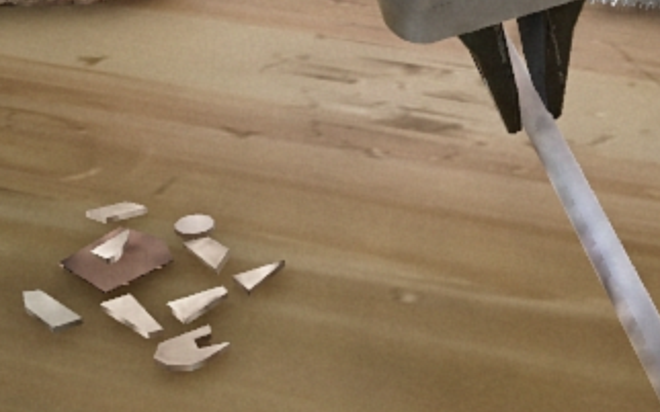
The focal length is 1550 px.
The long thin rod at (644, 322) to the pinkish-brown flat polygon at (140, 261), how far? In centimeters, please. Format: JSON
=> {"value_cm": 14.5}
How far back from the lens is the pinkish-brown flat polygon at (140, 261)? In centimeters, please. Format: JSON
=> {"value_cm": 38.0}
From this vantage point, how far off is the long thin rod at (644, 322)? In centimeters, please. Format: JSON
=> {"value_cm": 27.8}
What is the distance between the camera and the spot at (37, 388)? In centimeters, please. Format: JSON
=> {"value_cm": 34.1}
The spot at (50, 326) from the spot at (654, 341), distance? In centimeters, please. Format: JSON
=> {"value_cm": 14.8}
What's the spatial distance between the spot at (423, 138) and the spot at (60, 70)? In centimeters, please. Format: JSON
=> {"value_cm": 12.1}
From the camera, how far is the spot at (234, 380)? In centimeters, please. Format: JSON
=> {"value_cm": 34.0}
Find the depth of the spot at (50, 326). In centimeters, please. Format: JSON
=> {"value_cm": 35.8}
